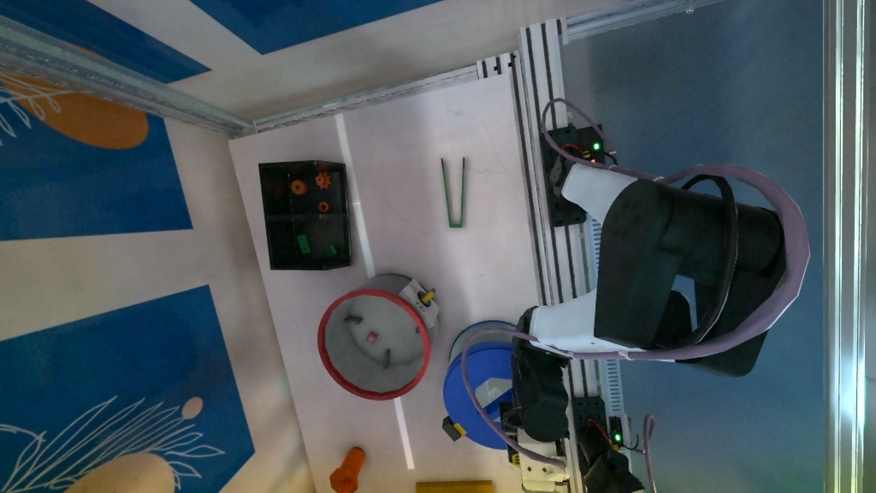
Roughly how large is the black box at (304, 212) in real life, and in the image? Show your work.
Physical size ≈ 24.1 cm
Edges: (301, 161), (309, 270)
Size in pixels = √((309 - 301)² + (270 - 161)²) = 109 px
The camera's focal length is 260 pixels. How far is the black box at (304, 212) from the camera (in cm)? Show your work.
Distance from the camera = focal length · physical size / size in pixels = 260 · 24.1 / 109 = 57.5 cm
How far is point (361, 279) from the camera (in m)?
0.650
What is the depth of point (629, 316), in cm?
17.4
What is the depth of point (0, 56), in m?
0.327
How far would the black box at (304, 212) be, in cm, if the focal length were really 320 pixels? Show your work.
Distance from the camera = focal length · physical size / size in pixels = 320 · 24.1 / 109 = 70.8 cm
